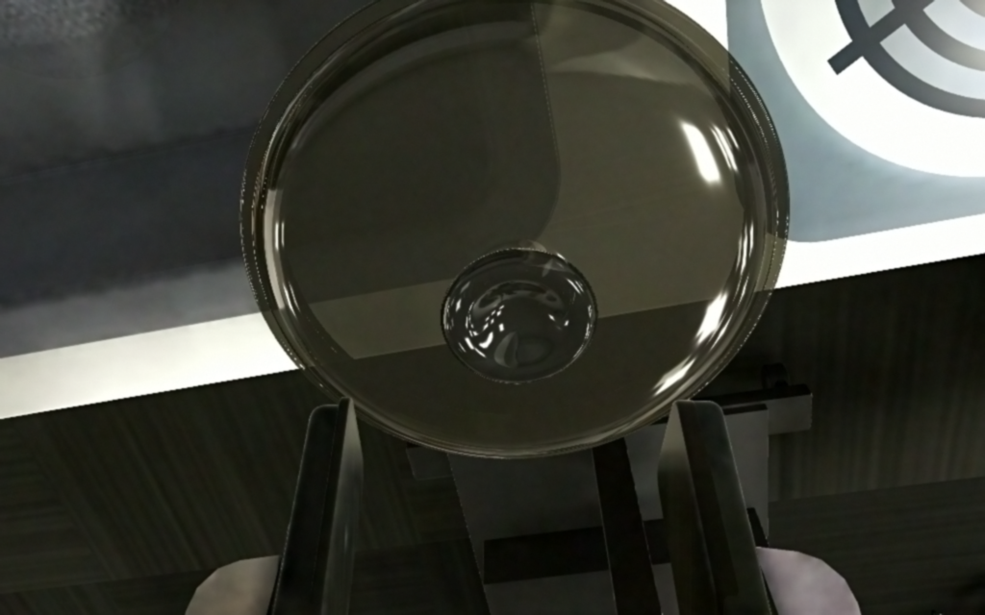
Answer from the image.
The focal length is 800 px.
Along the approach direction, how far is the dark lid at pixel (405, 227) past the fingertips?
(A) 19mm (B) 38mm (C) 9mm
(B)
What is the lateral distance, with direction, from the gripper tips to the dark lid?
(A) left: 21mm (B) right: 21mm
(A)
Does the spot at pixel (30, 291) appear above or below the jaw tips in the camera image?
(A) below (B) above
(B)
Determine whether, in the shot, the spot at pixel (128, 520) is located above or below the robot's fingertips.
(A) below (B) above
(A)
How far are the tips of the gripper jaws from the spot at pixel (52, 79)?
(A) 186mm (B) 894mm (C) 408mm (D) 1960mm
(A)
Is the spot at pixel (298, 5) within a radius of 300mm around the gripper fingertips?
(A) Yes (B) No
(A)
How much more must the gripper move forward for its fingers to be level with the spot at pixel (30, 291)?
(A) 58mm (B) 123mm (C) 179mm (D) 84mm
(A)
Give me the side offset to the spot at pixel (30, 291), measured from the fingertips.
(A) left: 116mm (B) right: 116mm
(A)
